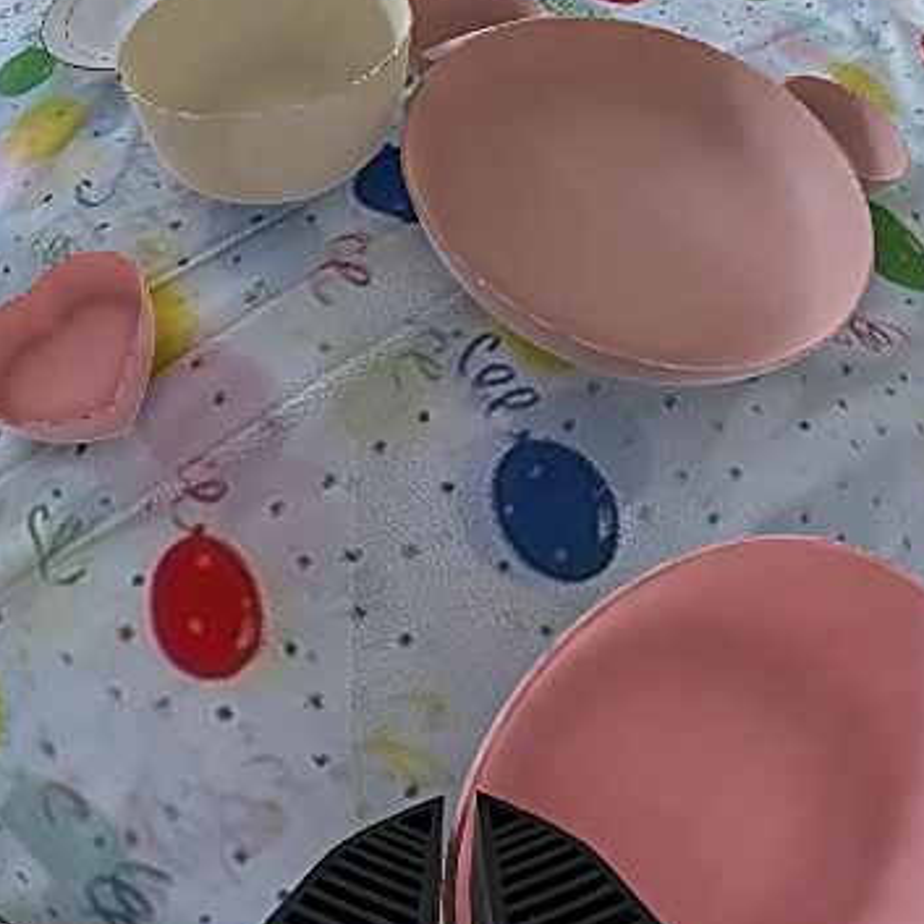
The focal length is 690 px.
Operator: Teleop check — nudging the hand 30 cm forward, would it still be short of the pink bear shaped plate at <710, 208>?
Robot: no
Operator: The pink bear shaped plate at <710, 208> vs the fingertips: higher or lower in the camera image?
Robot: higher
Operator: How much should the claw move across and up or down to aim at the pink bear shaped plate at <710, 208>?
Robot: right 10.2 cm / up 11.4 cm
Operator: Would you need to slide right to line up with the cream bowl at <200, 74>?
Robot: no
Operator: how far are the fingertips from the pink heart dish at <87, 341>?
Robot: 19.7 cm
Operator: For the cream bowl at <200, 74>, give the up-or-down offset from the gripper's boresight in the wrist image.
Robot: up 17.4 cm
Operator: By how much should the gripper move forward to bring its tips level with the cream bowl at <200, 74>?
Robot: 20.0 cm
